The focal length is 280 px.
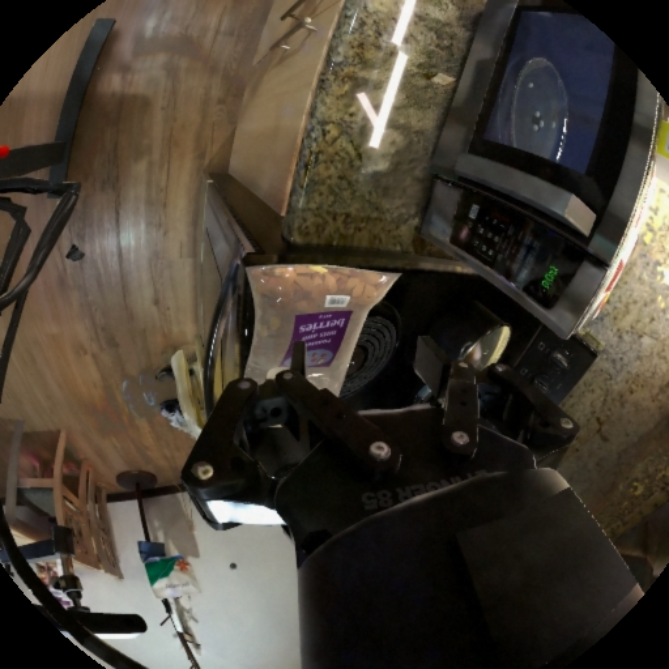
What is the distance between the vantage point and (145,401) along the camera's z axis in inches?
54.78

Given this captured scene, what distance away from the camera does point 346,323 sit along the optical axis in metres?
0.31

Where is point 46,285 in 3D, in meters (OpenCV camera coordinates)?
(-1.252, -0.213, 0.733)

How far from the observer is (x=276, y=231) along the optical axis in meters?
0.39

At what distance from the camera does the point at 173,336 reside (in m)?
1.25

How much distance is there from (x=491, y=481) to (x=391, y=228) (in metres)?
0.41

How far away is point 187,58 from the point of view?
1.752 feet

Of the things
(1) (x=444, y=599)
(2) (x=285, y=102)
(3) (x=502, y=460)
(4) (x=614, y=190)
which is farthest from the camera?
(2) (x=285, y=102)

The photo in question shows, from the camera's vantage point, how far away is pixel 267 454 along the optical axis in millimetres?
535

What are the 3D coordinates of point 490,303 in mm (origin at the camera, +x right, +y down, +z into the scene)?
(376, -74, 598)

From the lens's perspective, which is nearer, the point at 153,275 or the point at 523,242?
the point at 523,242

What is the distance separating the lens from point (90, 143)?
21.76 inches

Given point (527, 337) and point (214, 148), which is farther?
point (214, 148)

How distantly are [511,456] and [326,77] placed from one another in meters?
0.37

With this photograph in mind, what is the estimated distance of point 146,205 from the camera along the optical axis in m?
0.83

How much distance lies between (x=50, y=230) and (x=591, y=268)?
0.39m

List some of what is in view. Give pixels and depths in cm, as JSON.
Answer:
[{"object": "chair", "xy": [58, 469], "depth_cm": 93.0}]

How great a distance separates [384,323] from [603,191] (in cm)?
34.5
